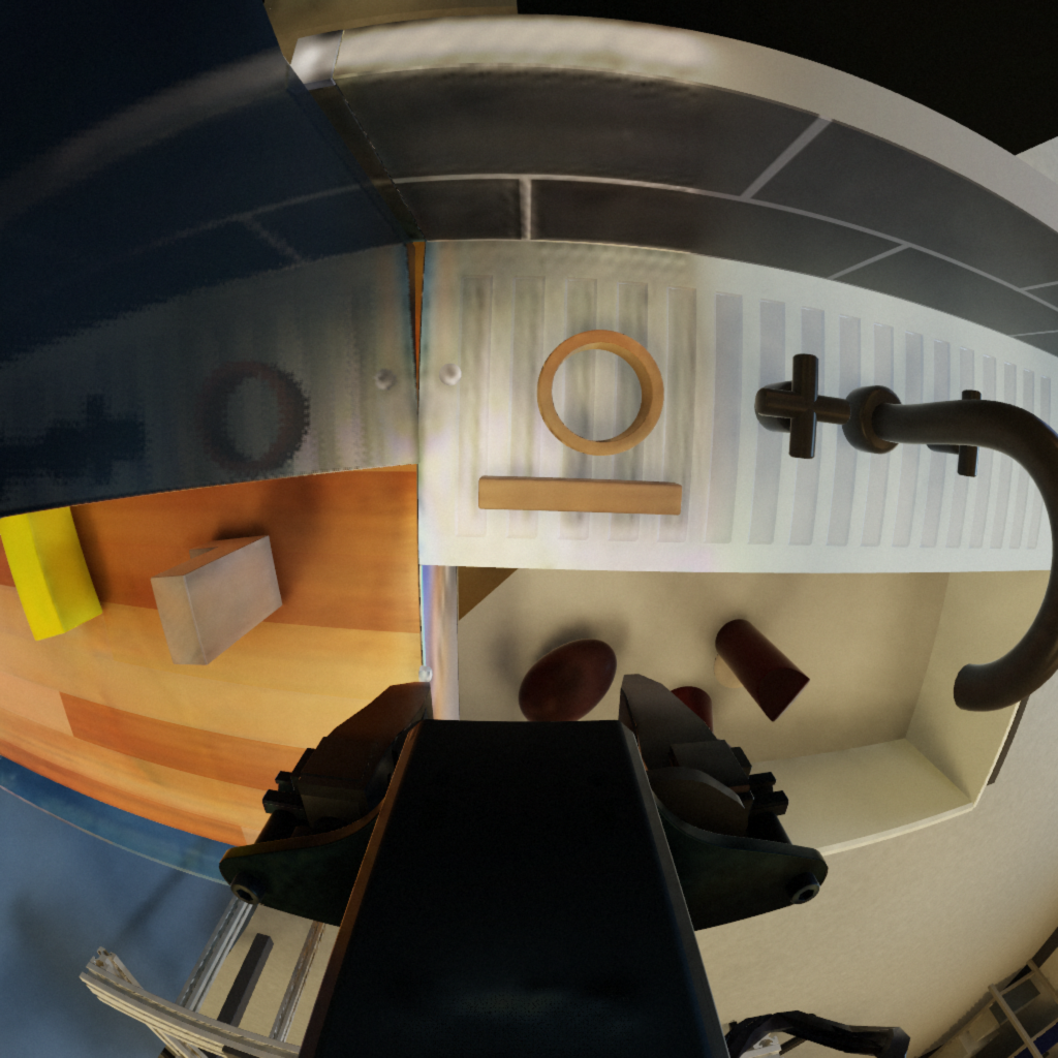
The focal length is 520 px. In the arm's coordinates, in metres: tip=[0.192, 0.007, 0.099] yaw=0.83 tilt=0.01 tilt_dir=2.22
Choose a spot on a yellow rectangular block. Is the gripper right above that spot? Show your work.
Yellow rectangular block: at (48, 562)
Going straight down, the gripper lands at: (525, 558)
Offset right in the picture ≈ -0.207 m
Offset up in the picture ≈ 0.026 m
Picture right, in the arm's axes = (cos(yaw), sin(yaw)) = (cos(0.83), sin(0.83)) = (0.675, 0.738)
Picture up, in the arm's axes = (-sin(yaw), cos(yaw)) = (-0.738, 0.675)
Move = offset right × picture right + offset up × picture up = -0.207 × (0.675, 0.738) + 0.026 × (-0.738, 0.675) = (-0.159, -0.135) m
Target = tip + move = (0.192, 0.007) + (-0.159, -0.135) = (0.033, -0.128) m
Length of the move = √((-0.159)² + (-0.135)²) = 0.209 m
Lined up (within 0.02 m)? 0.209 ≥ 0.02, so no
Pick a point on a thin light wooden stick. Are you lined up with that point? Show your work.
Thin light wooden stick: at (555, 493)
Going straight down, the gripper lands at: (525, 558)
Offset right in the picture ≈ 0.010 m
Offset up in the picture ≈ 0.048 m
Picture right, in the arm's axes = (cos(yaw), sin(yaw)) = (cos(0.83), sin(0.83)) = (0.675, 0.738)
Picture up, in the arm's axes = (-sin(yaw), cos(yaw)) = (-0.738, 0.675)
Move = offset right × picture right + offset up × picture up = 0.010 × (0.675, 0.738) + 0.048 × (-0.738, 0.675) = (-0.029, 0.040) m
Target = tip + move = (0.192, 0.007) + (-0.029, 0.040) = (0.163, 0.047) m
Length of the move = √((-0.029)² + 0.040²) = 0.049 m
Lined up (within 0.02 m)? 0.049 ≥ 0.02, so no
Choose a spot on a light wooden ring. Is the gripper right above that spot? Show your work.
Light wooden ring: at (625, 440)
Going straight down, the gripper lands at: (525, 558)
Offset right in the picture ≈ 0.032 m
Offset up in the picture ≈ 0.066 m
Picture right, in the arm's axes = (cos(yaw), sin(yaw)) = (cos(0.83), sin(0.83)) = (0.675, 0.738)
Picture up, in the arm's axes = (-sin(yaw), cos(yaw)) = (-0.738, 0.675)
Move = offset right × picture right + offset up × picture up = 0.032 × (0.675, 0.738) + 0.066 × (-0.738, 0.675) = (-0.027, 0.068) m
Target = tip + move = (0.192, 0.007) + (-0.027, 0.068) = (0.165, 0.075) m
Length of the move = √((-0.027)² + 0.068²) = 0.073 m
Lined up (within 0.02 m)? 0.073 ≥ 0.02, so no
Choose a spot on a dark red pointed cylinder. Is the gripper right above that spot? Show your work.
Dark red pointed cylinder: at (767, 667)
Going straight down, the gripper lands at: (525, 558)
Offset right in the picture ≈ 0.116 m
Offset up in the picture ≈ -0.039 m
Picture right, in the arm's axes = (cos(yaw), sin(yaw)) = (cos(0.83), sin(0.83)) = (0.675, 0.738)
Picture up, in the arm's axes = (-sin(yaw), cos(yaw)) = (-0.738, 0.675)
Move = offset right × picture right + offset up × picture up = 0.116 × (0.675, 0.738) + (-0.039) × (-0.738, 0.675) = (0.107, 0.059) m
Target = tip + move = (0.192, 0.007) + (0.107, 0.059) = (0.299, 0.066) m
Length of the move = √(0.107² + 0.059²) = 0.122 m
Lined up (within 0.02 m)? 0.122 ≥ 0.02, so no
